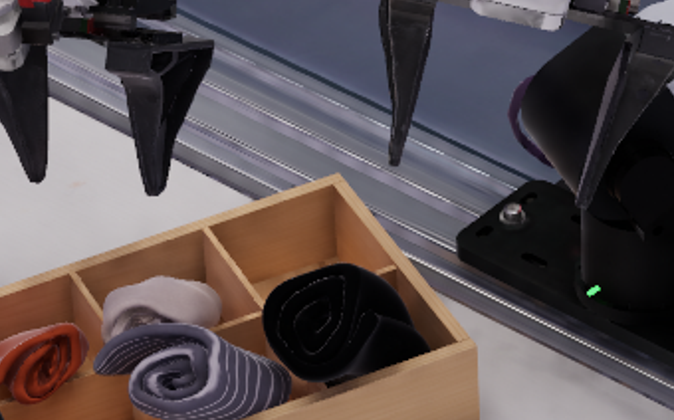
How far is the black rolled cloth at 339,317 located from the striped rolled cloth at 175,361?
roughly 0.09 m
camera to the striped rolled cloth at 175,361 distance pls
roughly 2.08 m
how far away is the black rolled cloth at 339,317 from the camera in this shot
roughly 2.11 m
